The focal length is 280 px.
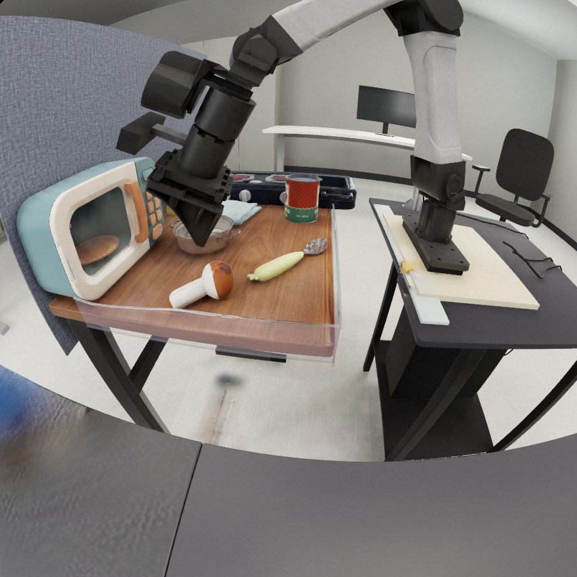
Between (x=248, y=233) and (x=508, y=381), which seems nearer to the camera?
(x=248, y=233)

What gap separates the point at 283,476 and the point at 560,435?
1.394 m

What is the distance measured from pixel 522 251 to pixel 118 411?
1363 millimetres

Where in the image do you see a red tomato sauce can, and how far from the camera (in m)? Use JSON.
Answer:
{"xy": [307, 191], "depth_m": 0.495}

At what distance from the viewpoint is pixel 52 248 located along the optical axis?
0.826 ft

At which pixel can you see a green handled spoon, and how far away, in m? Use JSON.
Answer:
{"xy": [274, 265], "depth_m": 0.374}

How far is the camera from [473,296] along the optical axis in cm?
34.7

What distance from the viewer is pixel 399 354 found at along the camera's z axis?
0.753 meters

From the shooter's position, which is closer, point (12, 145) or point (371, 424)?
point (12, 145)

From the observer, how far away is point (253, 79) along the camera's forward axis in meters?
0.229

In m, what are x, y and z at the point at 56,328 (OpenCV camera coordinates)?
(-0.364, 0.060, 0.339)

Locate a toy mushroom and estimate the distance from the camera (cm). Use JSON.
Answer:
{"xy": [214, 275], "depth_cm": 30.9}

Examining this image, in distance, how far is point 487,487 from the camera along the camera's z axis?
0.364ft

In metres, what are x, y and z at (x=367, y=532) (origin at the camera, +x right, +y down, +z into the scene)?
(0.039, 0.123, 0.103)

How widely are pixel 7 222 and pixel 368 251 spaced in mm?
1915

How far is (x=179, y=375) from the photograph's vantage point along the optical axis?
3.388 ft

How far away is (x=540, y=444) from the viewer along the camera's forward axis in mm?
124

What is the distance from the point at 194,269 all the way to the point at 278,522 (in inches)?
13.53

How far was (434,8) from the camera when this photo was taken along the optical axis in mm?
191
